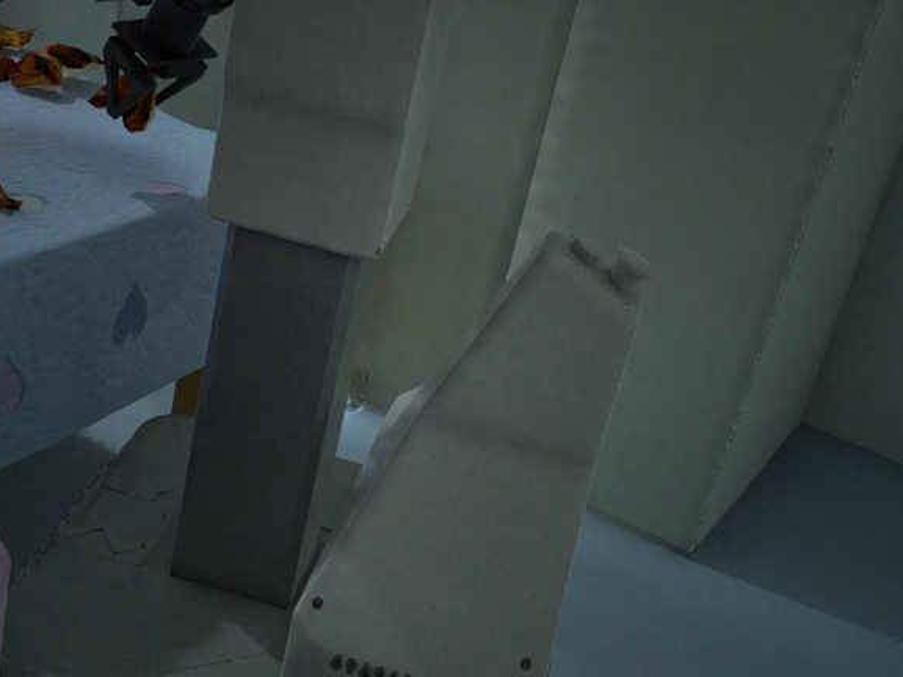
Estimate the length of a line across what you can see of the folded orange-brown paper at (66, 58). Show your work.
Physical span: about 6.9 cm
Edge pixels: (45, 49), (92, 69)
Span in the image = sqrt((92 - 45)^2 + (69 - 49)^2) = 51 px
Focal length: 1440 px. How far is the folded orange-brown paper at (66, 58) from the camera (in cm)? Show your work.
Depth = focal length * physical span / span in the image = 1440 * 6.9 / 51 = 194.8 cm
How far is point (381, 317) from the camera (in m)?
2.288
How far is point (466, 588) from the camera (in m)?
1.226
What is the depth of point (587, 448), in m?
1.294
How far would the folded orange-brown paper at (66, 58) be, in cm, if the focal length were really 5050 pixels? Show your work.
Depth = focal length * physical span / span in the image = 5050 * 6.9 / 51 = 683.2 cm
